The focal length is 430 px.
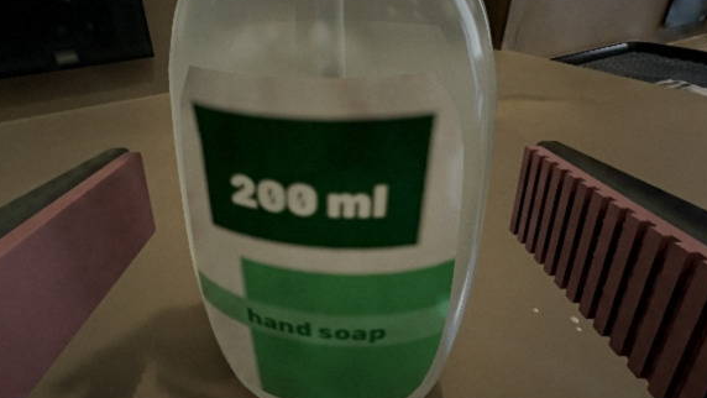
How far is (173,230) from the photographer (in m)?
0.189

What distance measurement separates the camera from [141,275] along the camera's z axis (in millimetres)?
163

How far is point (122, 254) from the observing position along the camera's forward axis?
7.8cm

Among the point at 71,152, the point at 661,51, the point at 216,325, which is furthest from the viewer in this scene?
the point at 661,51

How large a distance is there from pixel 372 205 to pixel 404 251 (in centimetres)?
1.2

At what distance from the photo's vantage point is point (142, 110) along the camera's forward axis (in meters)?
0.320

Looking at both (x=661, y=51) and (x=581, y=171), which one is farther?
(x=661, y=51)

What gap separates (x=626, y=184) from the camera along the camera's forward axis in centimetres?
6.9

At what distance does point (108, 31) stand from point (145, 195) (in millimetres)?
286

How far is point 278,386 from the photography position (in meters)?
0.102

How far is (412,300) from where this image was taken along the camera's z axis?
3.32 inches

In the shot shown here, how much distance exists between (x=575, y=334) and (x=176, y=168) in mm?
208

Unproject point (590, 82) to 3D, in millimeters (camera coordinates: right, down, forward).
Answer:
(196, -98, 384)

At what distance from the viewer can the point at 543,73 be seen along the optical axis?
40.6cm

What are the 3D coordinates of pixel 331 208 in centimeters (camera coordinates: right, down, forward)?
(-0.4, 0.2, 7.2)

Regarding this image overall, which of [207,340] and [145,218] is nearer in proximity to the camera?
[145,218]

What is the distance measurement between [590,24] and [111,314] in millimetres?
722
